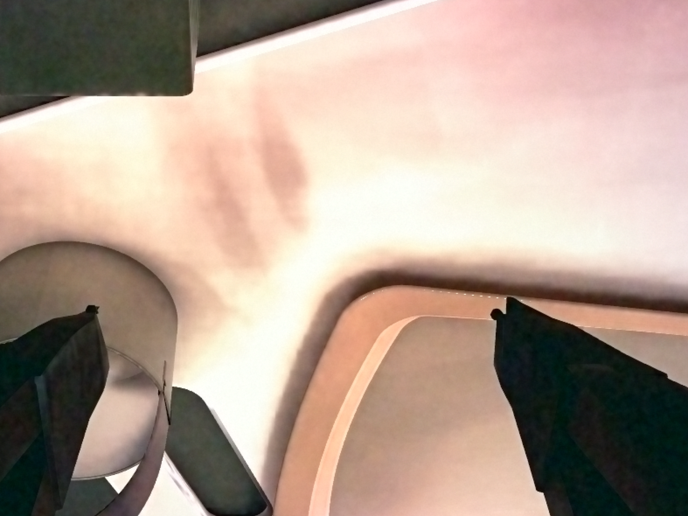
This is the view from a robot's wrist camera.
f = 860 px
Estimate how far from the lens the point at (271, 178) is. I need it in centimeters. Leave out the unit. 21.1
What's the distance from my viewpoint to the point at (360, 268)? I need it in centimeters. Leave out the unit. 23.3
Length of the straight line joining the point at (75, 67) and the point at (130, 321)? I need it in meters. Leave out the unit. 0.075
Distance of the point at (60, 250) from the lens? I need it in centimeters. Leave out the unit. 21.5
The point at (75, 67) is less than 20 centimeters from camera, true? yes
